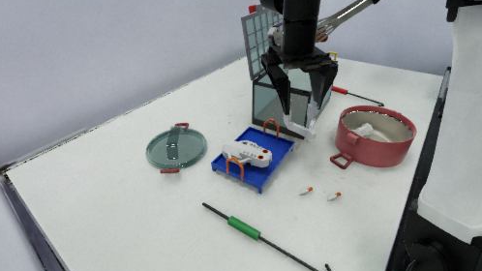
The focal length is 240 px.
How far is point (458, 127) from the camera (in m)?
0.208
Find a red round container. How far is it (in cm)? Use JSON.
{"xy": [385, 143], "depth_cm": 47.1}
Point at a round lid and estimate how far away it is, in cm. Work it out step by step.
Position in the image: (159, 152)
Opposite edges: (150, 165), (202, 134)
Size in pixels = sqrt((202 - 150)^2 + (165 - 134)^2) = 61 px
True size: about 14.4 cm
Depth = focal length * true size / size in pixels = 240 * 14.4 / 61 = 56.7 cm
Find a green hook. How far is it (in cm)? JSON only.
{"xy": [231, 222], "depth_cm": 40.9}
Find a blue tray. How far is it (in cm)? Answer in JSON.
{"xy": [272, 142], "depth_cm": 56.9}
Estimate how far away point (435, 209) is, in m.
0.235
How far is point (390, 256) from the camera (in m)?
0.363
